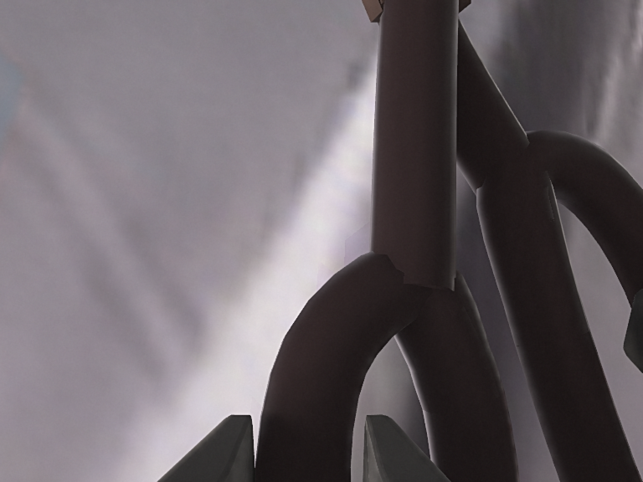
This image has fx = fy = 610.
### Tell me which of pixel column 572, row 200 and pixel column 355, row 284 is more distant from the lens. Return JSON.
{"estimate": "pixel column 572, row 200"}

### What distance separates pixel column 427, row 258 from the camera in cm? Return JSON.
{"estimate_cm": 8}

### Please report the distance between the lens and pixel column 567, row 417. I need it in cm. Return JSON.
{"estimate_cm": 10}

